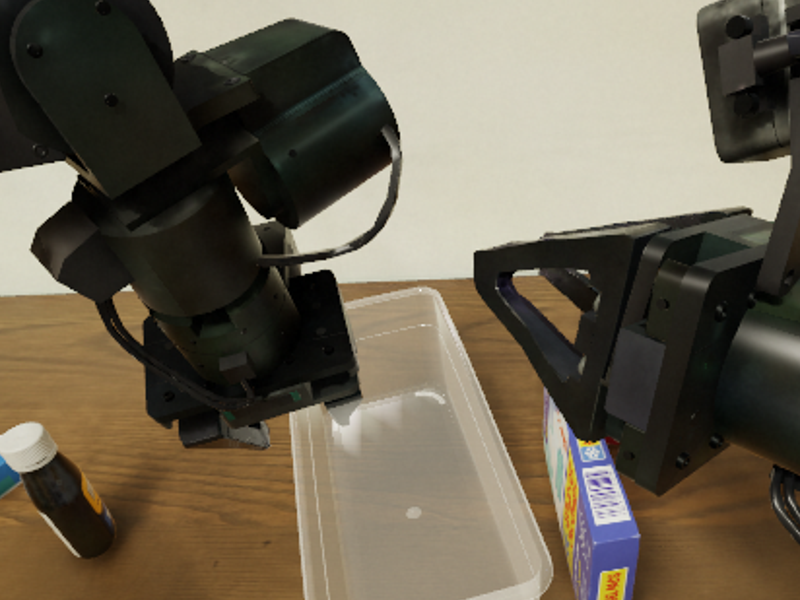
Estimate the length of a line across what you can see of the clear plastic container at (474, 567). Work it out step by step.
True size ≈ 13.1 cm
Opposite edges: (299, 530), (510, 460)
Apparent size = sqrt((510 - 299)^2 + (530 - 460)^2) = 222 px
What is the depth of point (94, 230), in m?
0.246
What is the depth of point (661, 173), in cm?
69.3
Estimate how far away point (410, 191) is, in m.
0.724
